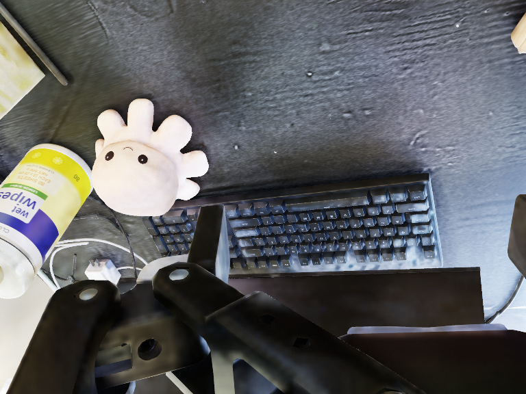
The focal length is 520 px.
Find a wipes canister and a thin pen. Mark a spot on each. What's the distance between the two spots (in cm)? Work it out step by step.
Wipes canister: pixel (52, 178), depth ≈ 73.2 cm
Thin pen: pixel (46, 62), depth ≈ 66.7 cm
Gap across the image ≈ 14.9 cm
Depth gap = 73.2 - 66.7 = 6.5 cm
Straight-line distance = √(gap across the image² + depth gap²) = √(14.9² + 6.5²) = 16.3 cm
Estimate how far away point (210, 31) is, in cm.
59.9
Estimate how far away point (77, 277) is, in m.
1.02
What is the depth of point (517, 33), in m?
0.50
